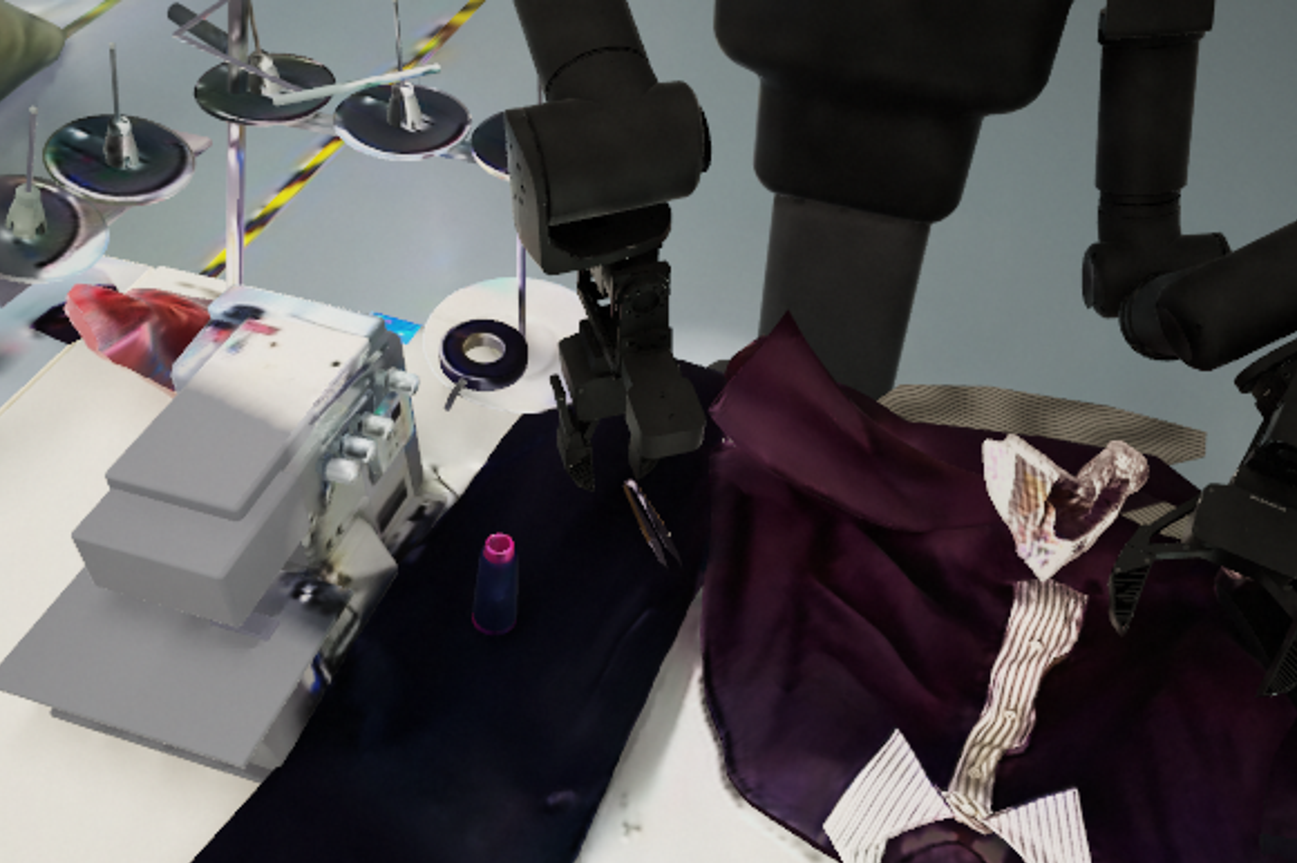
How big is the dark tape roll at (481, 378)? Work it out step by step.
Actual size ≈ 8.5 cm
Edges: (438, 355), (527, 355)
Apparent size = 527 − 438 = 89 px
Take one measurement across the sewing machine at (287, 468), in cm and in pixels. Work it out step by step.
Actual size ≈ 39.4 cm
Edges: (120, 738), (382, 318)
Apparent size = √((382 − 120)² + (738 − 318)²) = 495 px
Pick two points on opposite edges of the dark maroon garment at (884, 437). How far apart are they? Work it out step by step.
Actual size ≈ 38.3 cm
Edges: (733, 377), (1109, 526)
Apparent size = √((1109 − 733)² + (526 − 377)²) = 404 px
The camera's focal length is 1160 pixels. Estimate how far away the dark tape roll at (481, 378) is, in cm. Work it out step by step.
Distance from the camera = focal length × actual size / apparent size = 1160 × 8.5 / 89 = 110.8 cm
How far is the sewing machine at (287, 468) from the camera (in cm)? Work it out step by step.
Distance from the camera = focal length × actual size / apparent size = 1160 × 39.4 / 495 = 92.3 cm
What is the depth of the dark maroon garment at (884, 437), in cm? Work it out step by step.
Distance from the camera = focal length × actual size / apparent size = 1160 × 38.3 / 404 = 110.0 cm
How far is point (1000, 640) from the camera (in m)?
1.05
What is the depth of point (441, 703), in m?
0.96
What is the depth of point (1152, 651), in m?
1.03
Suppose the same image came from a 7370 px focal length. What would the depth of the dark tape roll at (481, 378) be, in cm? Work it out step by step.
Distance from the camera = focal length × actual size / apparent size = 7370 × 8.5 / 89 = 703.9 cm
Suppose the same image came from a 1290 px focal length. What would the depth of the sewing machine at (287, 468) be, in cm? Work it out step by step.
Distance from the camera = focal length × actual size / apparent size = 1290 × 39.4 / 495 = 102.7 cm
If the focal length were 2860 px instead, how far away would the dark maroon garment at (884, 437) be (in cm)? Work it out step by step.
Distance from the camera = focal length × actual size / apparent size = 2860 × 38.3 / 404 = 271.1 cm
